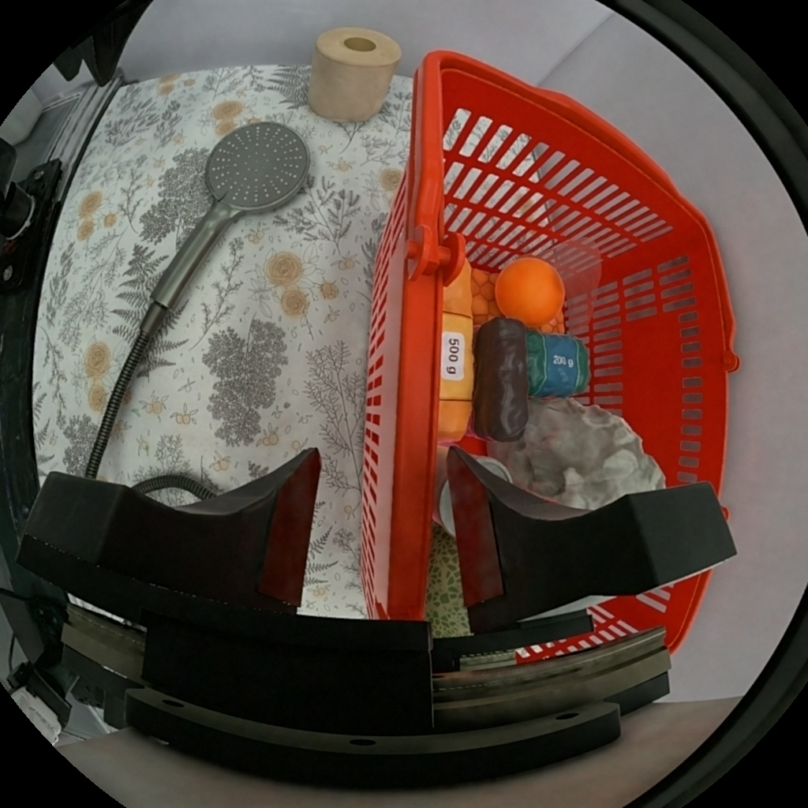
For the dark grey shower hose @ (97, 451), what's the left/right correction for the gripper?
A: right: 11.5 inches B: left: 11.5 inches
B: left: 11.5 inches
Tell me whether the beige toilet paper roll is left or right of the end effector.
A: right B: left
B: left
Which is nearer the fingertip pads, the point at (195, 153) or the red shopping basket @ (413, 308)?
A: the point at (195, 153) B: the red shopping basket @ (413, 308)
B: the red shopping basket @ (413, 308)
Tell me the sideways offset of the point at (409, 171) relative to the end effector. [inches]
right: 0.5 inches
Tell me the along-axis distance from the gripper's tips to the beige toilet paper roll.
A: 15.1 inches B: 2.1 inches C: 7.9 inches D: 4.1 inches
A: 15.1 inches
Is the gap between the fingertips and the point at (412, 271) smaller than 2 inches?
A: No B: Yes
A: No
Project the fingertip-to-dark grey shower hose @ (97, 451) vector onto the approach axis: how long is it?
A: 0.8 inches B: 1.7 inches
B: 1.7 inches
